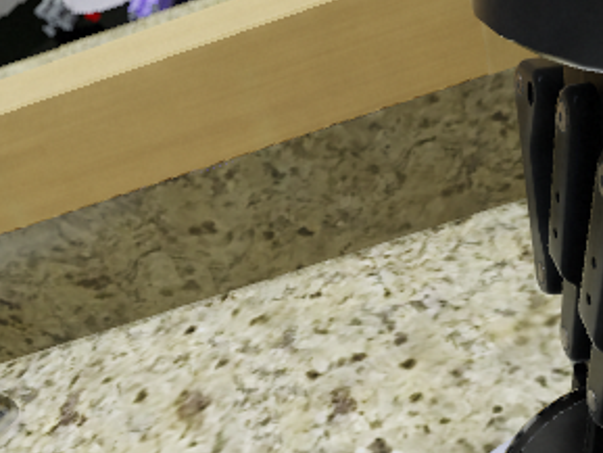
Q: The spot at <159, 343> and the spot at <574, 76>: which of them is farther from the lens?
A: The spot at <159, 343>, it's more distant.
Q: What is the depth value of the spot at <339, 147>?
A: 0.393 m.
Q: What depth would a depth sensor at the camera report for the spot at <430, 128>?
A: I'd estimate 0.395 m.
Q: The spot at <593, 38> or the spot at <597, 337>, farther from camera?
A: The spot at <597, 337>, I'd say.
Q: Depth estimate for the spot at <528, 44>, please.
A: The spot at <528, 44> sits about 0.116 m away.
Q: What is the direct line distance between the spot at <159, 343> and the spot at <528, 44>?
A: 0.329 m or so.
